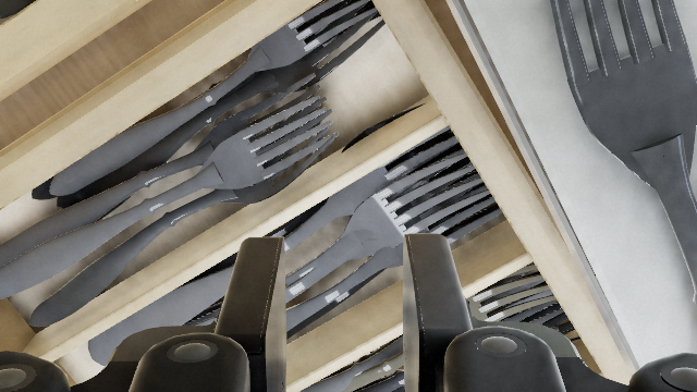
In terms of distance to the camera, between the metal fork at [657, 96] and the surface at [183, 375] the larger belongs to the metal fork at [657, 96].
From the lens, the surface at [652, 115] is about 15.6 centimetres away.
The distance between the lens and the surface at [174, 382] is 8.3 centimetres.
The surface at [432, 68] sits 29.9 centimetres from the camera.
Seen from the camera, of the surface at [242, 10] and the surface at [610, 64] the further one is the surface at [242, 10].
The surface at [579, 370] has a depth from the camera of 9.5 centimetres.
